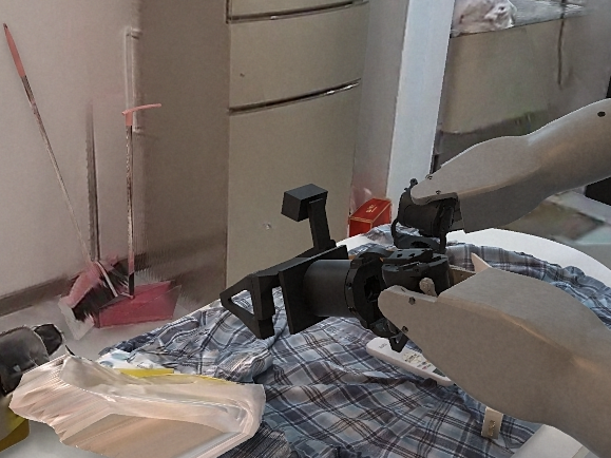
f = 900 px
What's the depth to the spot at <294, 363>? -> 1.32 meters
Is it the spot at <592, 126> or the dustpan located at <133, 303> that's closer to the camera? -> the spot at <592, 126>
Is the spot at <46, 370> at less than 2 meters from the camera? -> yes
Order the spot at <346, 346> and the broom located at <87, 301> by distance to the camera: which is closest? -> the spot at <346, 346>
distance from camera to the spot at <258, 425>? -> 1.12 meters
